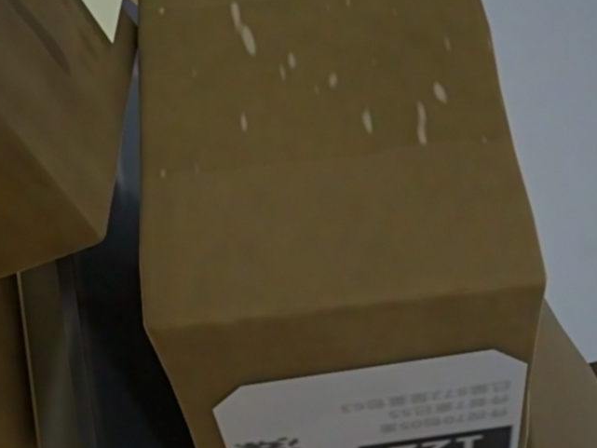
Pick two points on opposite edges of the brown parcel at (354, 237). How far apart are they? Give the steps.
Physical span ≈ 7.7 cm
Opposite edges: (139, 263), (534, 217)
Span in the image = √((534 − 139)² + (263 − 217)²) = 398 px
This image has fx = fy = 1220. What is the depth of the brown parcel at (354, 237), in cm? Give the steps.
Depth = focal length × physical span ÷ span in the image = 1220 × 7.7 ÷ 398 = 23.6 cm
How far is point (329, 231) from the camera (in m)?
0.24
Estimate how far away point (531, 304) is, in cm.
23.4
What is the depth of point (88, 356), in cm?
32.7
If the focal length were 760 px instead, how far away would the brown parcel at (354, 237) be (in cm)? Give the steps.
Depth = focal length × physical span ÷ span in the image = 760 × 7.7 ÷ 398 = 14.7 cm
